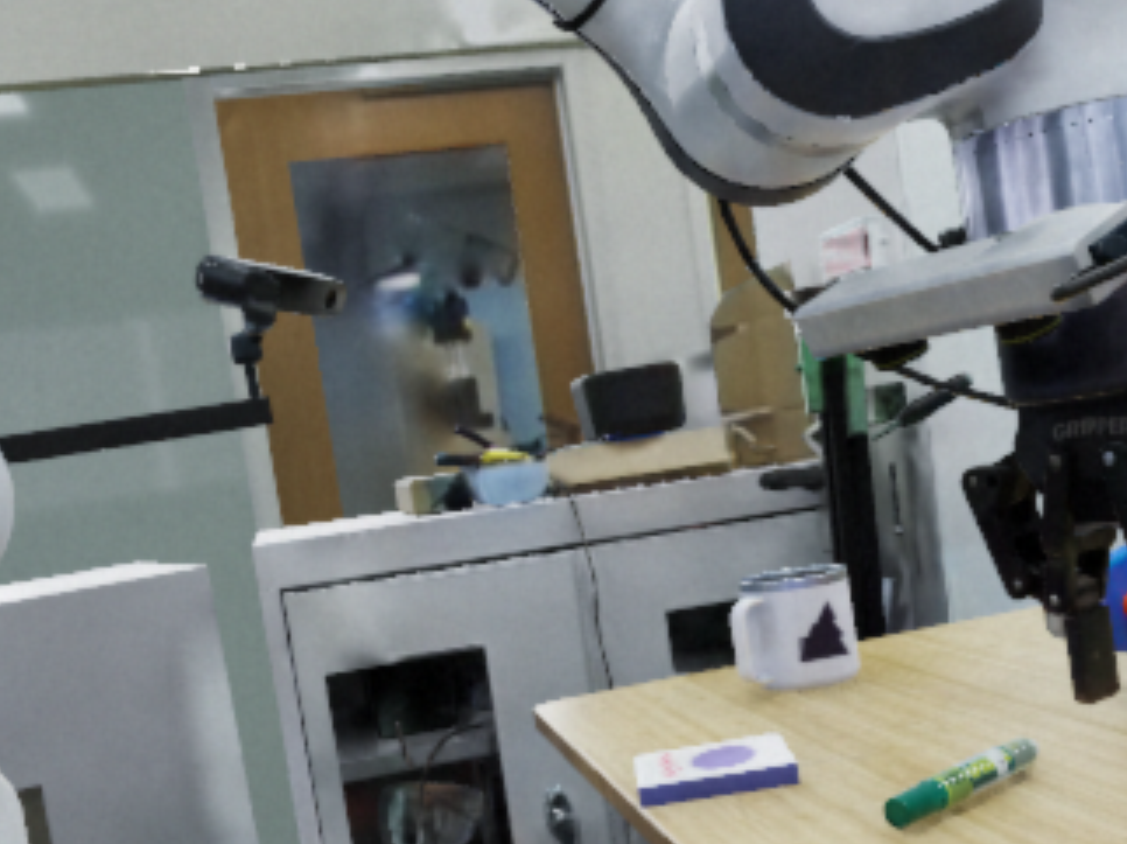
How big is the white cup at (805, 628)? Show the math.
True size ≈ 10.3 cm
Opposite edges: (732, 639), (853, 621)
Apparent size = √((853 - 732)² + (639 - 621)²) = 122 px
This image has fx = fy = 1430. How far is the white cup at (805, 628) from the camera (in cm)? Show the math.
Depth = focal length · true size / apparent size = 1430 · 10.3 / 122 = 120.7 cm
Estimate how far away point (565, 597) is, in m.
1.725
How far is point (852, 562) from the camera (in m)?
1.571
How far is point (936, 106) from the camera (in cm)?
52.9
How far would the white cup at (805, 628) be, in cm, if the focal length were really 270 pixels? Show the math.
Depth = focal length · true size / apparent size = 270 · 10.3 / 122 = 22.8 cm
